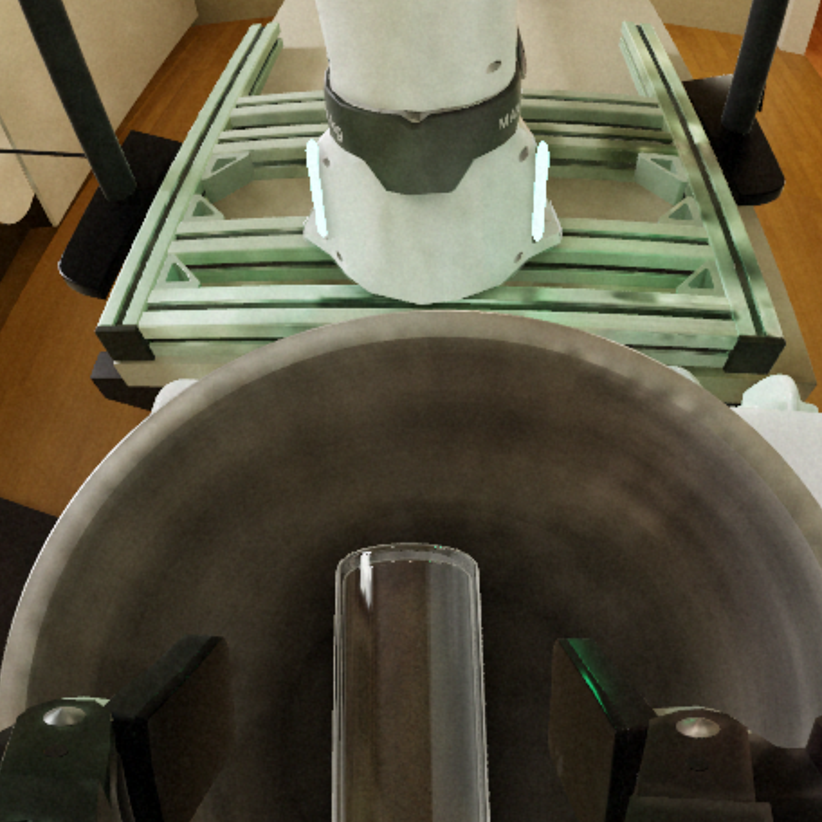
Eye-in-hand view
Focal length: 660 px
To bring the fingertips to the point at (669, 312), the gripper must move 18.1 cm to the right, 12.8 cm up and 31.7 cm forward.
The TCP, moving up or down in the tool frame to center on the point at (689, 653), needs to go 1.5 cm down.
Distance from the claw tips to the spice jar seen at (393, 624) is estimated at 4.8 cm.
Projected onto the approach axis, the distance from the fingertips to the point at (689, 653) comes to 5.1 cm.
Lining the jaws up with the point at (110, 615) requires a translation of 6.8 cm to the left and 0.2 cm up.
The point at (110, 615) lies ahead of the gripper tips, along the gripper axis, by 2.9 cm.
